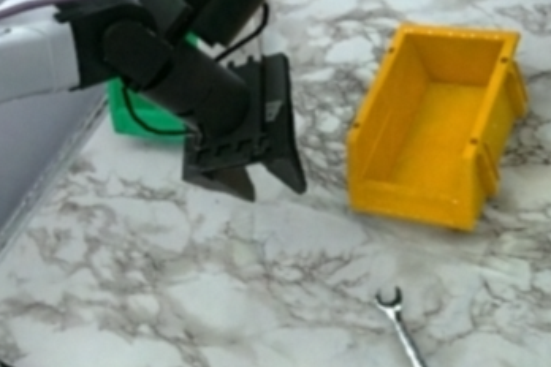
From where the picture was taken, the orange bin at (x=452, y=111) is about 38 inches away.
Edge to edge, the orange bin at (x=452, y=111) spans 5 inches.
The depth of the silver open-end wrench is 33 inches.
